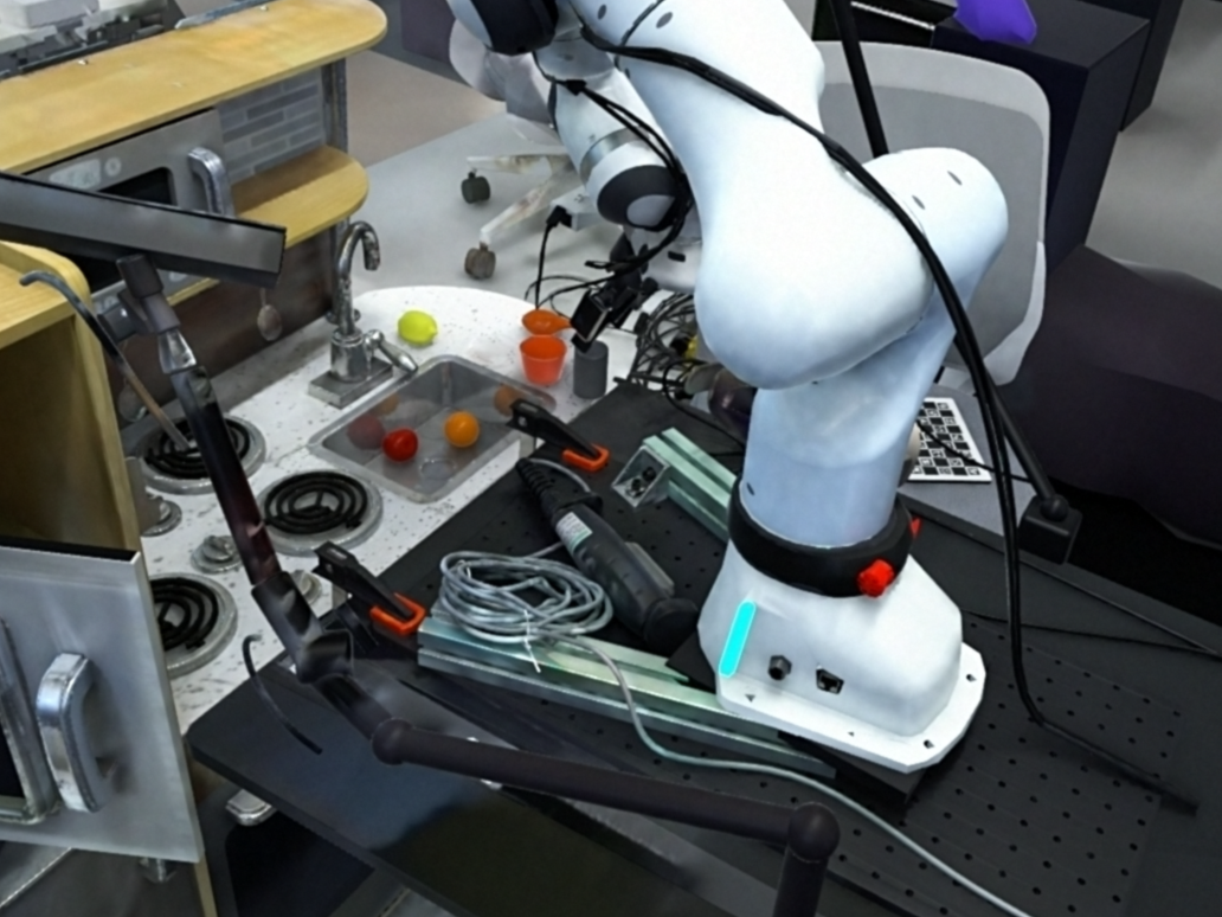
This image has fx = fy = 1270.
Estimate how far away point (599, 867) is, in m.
0.869
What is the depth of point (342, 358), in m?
1.489
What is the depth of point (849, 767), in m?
0.903
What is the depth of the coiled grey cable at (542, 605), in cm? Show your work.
Real size ≈ 13.4 cm
Edges: (439, 593), (611, 613)
Size in the image = √((611 - 439)² + (613 - 593)²) = 173 px
Depth = focal length × real size / size in the image = 1270 × 13.4 / 173 = 98.4 cm
